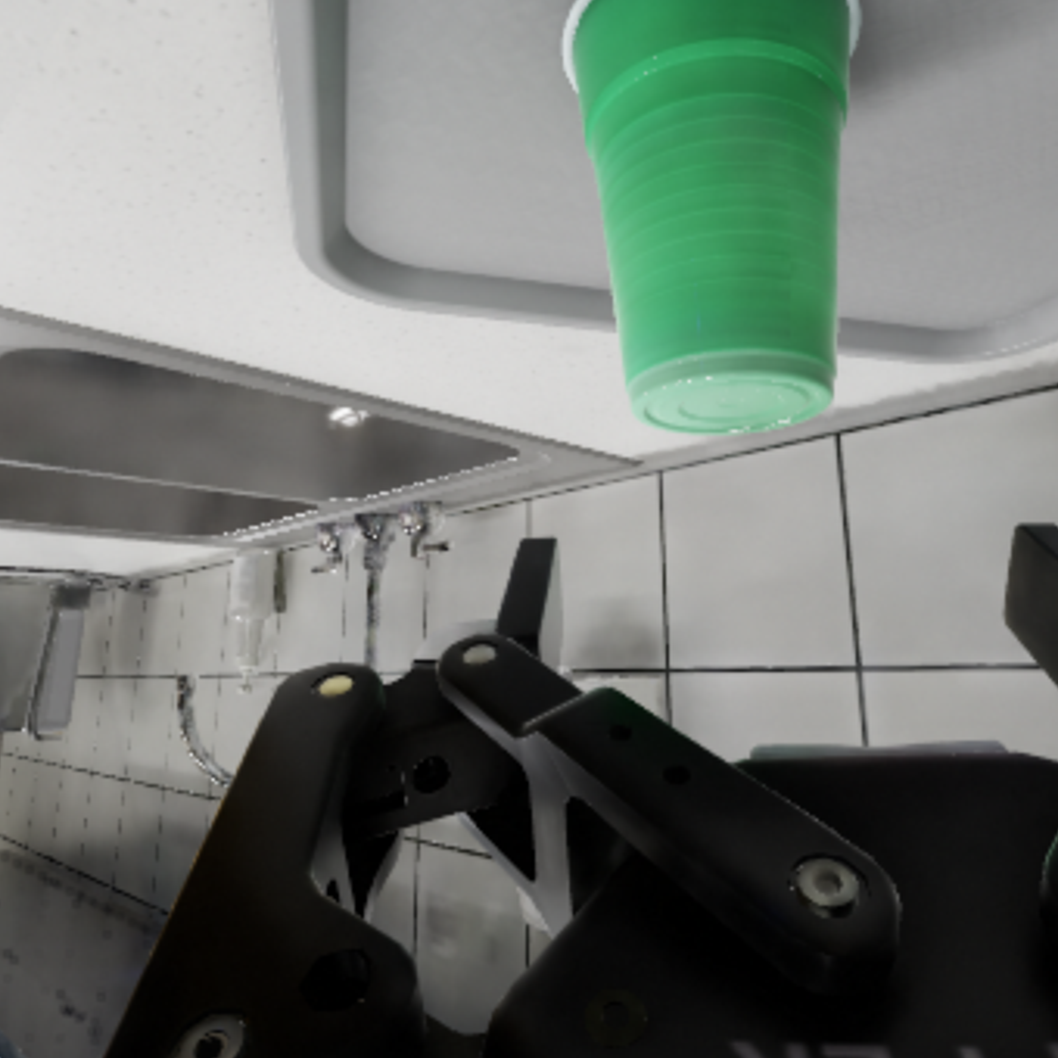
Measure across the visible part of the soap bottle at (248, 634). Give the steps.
True size ~ 22.8 cm
Endpoints: (244, 693), (255, 547)
Size in the image = sqrt((255 - 244)**2 + (693 - 547)**2) = 146 px
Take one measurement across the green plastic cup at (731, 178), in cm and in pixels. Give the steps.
True size ~ 6.8 cm
Endpoints: (597, 178), (839, 178)
Size in the image = 839 - 597 = 242 px
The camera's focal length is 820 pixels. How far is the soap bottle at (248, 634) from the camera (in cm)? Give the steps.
Depth = focal length * true size / size in the image = 820 * 22.8 / 146 = 128.1 cm
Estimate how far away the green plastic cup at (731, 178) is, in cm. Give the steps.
Depth = focal length * true size / size in the image = 820 * 6.8 / 242 = 23.0 cm
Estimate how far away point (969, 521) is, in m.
0.636
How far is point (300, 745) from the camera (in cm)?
9.5
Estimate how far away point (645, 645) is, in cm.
82.9
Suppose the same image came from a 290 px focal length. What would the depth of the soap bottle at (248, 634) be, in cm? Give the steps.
Depth = focal length * true size / size in the image = 290 * 22.8 / 146 = 45.3 cm
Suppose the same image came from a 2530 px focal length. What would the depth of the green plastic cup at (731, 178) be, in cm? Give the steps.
Depth = focal length * true size / size in the image = 2530 * 6.8 / 242 = 71.1 cm
